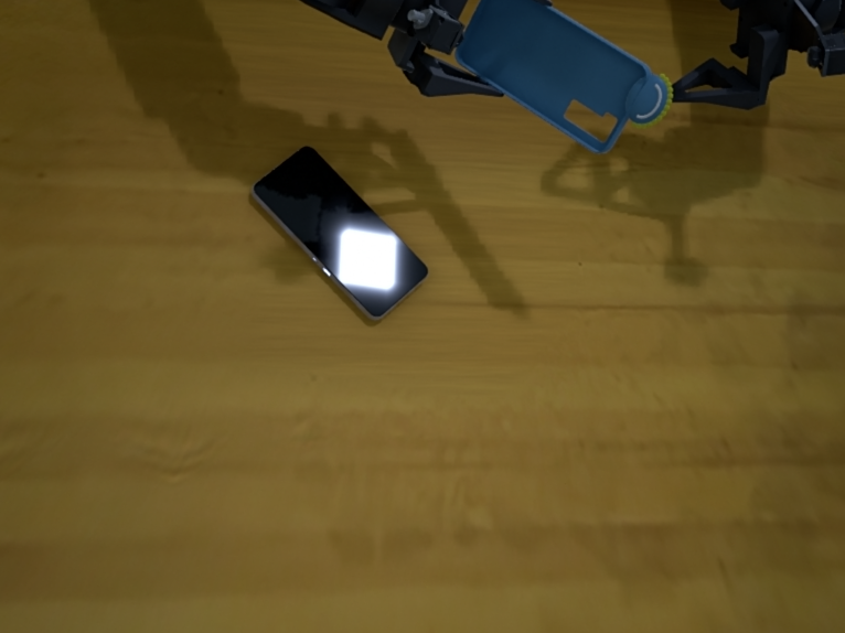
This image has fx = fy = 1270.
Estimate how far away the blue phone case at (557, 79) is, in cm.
102.9
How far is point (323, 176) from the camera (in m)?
1.13
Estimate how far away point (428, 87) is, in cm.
103.6
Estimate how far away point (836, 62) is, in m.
1.03
